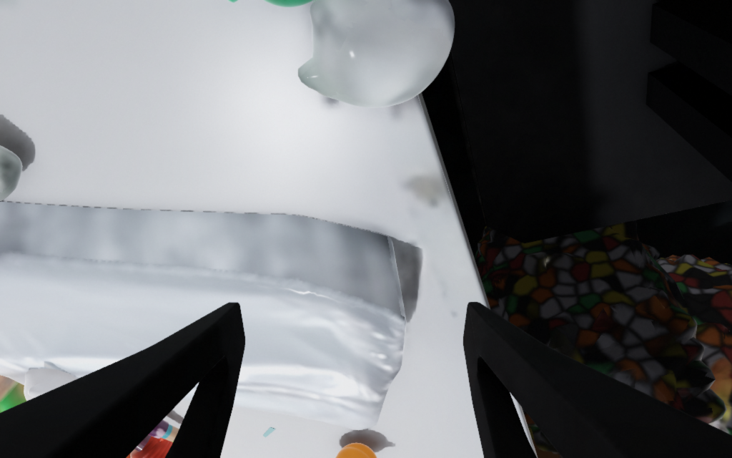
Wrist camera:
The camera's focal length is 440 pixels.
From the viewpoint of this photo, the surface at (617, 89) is sixty-five centimetres away.
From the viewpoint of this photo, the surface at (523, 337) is nine centimetres away.
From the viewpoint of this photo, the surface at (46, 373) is twenty-five centimetres away.
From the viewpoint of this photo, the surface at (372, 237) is nineteen centimetres away.
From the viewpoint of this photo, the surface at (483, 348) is ten centimetres away.
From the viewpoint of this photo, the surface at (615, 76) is sixty-three centimetres away.
